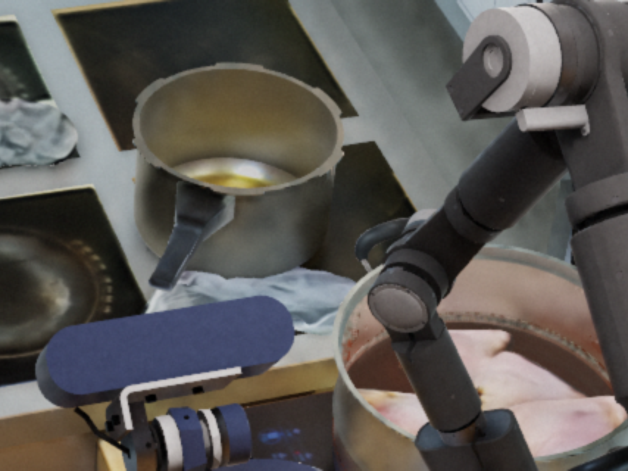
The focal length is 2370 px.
* **estimated depth of point column 112, row 86:** 2.9 m
* **estimated depth of the grey rag at column 31, row 136:** 2.7 m
* **point column 424, row 131 camera depth:** 2.8 m
* **foreground pick, point column 596, row 2 vs point column 149, row 206:** Point column 596, row 2
* **depth to the metal saucepan at column 241, row 164:** 2.8 m
* **depth reading for point column 419, row 299:** 1.9 m
